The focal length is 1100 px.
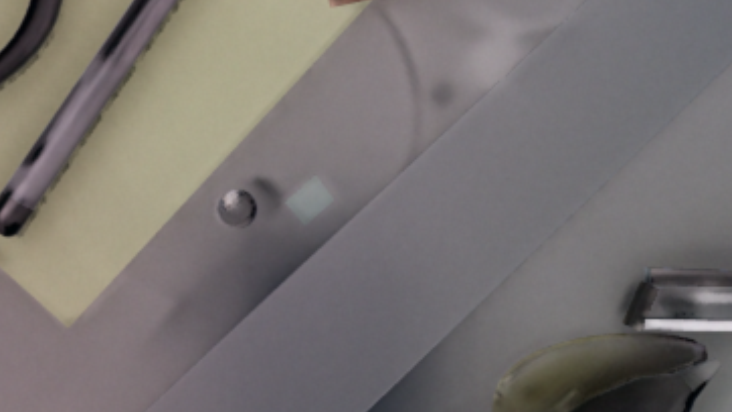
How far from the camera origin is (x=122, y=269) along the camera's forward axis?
242mm

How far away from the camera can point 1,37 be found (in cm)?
23.6

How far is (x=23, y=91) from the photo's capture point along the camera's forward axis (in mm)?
238

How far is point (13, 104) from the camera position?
0.780 feet

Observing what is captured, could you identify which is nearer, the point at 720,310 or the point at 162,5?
the point at 162,5

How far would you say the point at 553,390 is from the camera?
25.2cm

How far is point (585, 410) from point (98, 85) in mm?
128

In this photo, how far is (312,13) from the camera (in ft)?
0.799

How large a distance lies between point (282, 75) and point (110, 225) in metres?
0.050

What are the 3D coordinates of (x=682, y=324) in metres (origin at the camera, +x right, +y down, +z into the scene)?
(0.072, 0.027, 0.251)

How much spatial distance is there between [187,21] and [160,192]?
0.038m

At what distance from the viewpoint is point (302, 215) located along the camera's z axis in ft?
0.808

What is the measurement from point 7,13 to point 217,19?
0.045 m

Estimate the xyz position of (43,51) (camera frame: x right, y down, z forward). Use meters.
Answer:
(-0.070, -0.034, 0.238)

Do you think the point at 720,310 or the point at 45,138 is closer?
the point at 45,138

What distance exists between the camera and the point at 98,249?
0.241 meters
